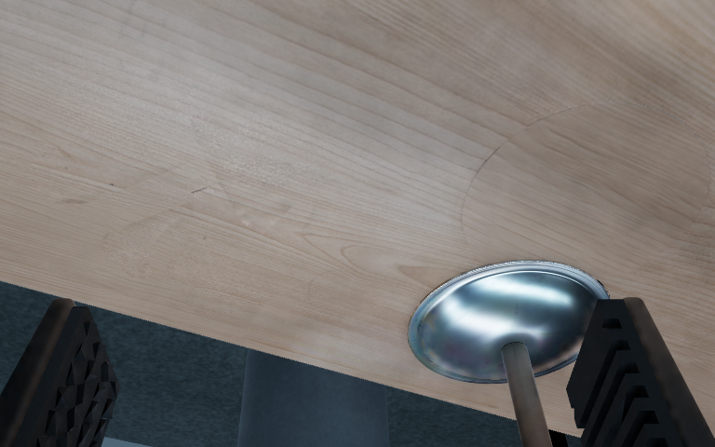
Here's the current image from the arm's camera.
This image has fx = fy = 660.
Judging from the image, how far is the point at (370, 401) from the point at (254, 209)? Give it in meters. around 0.425 m
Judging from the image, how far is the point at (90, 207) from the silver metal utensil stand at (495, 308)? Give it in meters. around 0.266 m
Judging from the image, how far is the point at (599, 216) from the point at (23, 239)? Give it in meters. around 0.356 m
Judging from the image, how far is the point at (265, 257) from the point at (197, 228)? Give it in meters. around 0.048 m
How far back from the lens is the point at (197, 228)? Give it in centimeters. around 40.3 cm
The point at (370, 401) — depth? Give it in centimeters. around 75.3 cm
